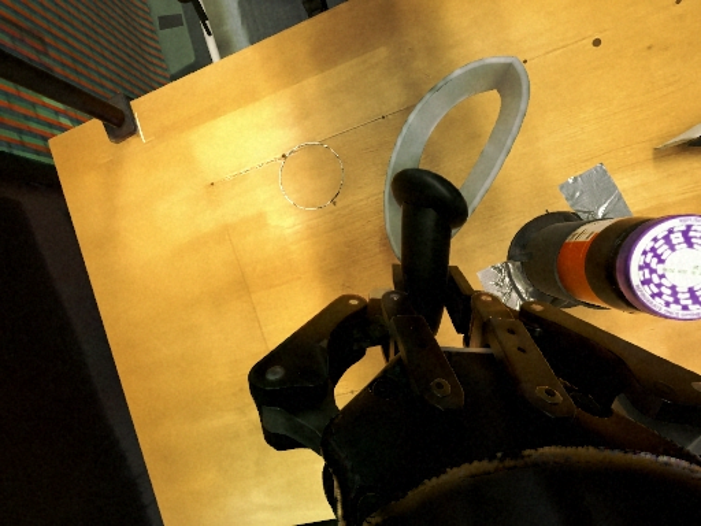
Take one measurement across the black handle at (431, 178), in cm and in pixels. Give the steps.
Real span: about 5.2 cm
Edges: (388, 161), (481, 199)
Apparent span = sqrt((481 - 388)^2 + (199 - 161)^2) = 100 px
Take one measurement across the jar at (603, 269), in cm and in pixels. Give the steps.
Real span: about 6.6 cm
Edges: (599, 305), (609, 219)
Apparent span = sqrt((609 - 599)^2 + (305 - 219)^2) = 87 px
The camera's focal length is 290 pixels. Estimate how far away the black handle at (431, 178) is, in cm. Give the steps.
Distance = focal length * real span / apparent span = 290 * 5.2 / 100 = 15.1 cm
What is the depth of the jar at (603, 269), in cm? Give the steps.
Distance = focal length * real span / apparent span = 290 * 6.6 / 87 = 22.0 cm
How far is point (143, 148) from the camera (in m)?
0.382
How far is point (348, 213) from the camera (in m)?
0.344
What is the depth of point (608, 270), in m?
0.198
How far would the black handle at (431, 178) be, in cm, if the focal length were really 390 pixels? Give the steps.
Distance = focal length * real span / apparent span = 390 * 5.2 / 100 = 20.3 cm
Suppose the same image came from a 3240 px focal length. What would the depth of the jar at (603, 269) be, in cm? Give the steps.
Distance = focal length * real span / apparent span = 3240 * 6.6 / 87 = 245.8 cm
